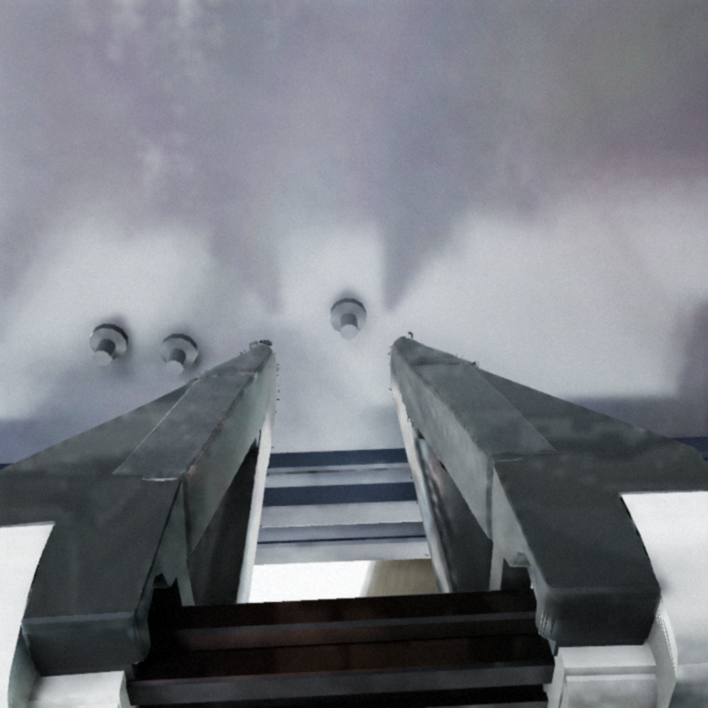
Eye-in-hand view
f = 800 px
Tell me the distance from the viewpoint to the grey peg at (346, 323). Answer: 17.3 cm
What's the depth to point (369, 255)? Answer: 17.3 cm
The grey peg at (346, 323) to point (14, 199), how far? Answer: 7.3 cm
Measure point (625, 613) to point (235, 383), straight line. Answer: 7.5 cm
